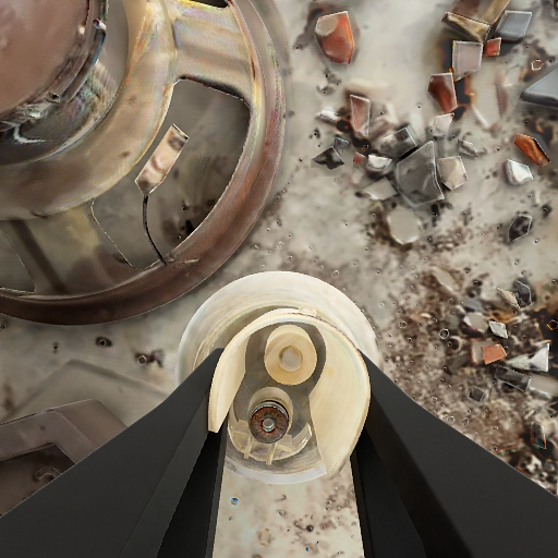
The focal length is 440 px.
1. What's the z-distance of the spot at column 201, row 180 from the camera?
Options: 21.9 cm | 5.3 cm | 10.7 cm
21.9 cm
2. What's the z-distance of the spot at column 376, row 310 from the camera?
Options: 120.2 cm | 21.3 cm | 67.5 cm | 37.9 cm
21.3 cm
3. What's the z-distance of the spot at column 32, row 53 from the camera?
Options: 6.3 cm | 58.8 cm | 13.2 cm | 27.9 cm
13.2 cm
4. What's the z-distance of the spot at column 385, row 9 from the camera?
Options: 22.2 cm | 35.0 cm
22.2 cm
